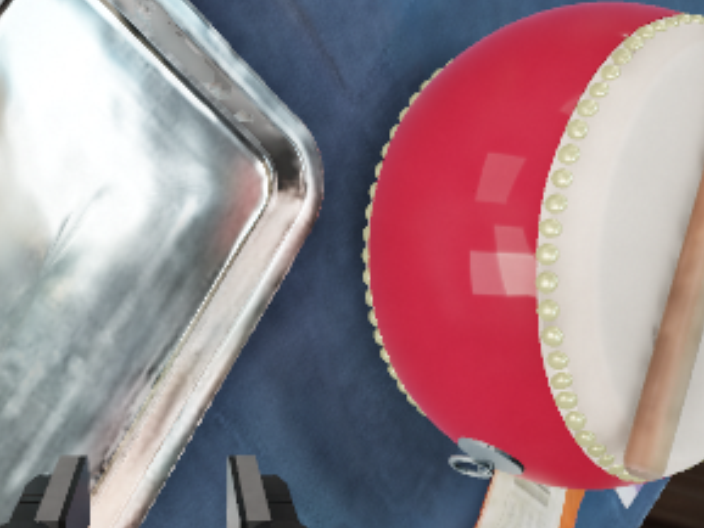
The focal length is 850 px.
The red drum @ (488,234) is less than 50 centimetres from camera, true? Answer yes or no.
Yes.
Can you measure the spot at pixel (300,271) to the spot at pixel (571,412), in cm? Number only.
13.3
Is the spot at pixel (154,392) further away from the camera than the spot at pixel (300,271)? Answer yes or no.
No.
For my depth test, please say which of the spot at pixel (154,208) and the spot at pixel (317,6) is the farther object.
spot at pixel (317,6)
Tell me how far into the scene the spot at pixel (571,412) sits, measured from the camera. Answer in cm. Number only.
37.3
